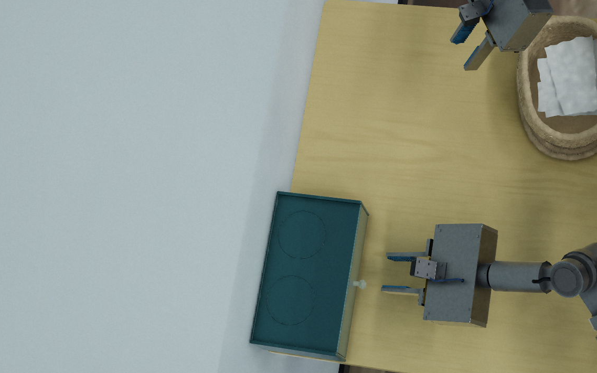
the dark green box near 326,253 depth estimate (centimeters) ... 166
lens-to-white tissues near 571,86 distance (centimeters) ... 165
the surface at 380,34 camera range (centimeters) ... 182
sensor-to-surface at 444,300 distance (centimeters) ... 153
the surface at 572,332 camera range (centimeters) ... 163
sensor-to-surface at 442,174 distance (centimeters) ... 173
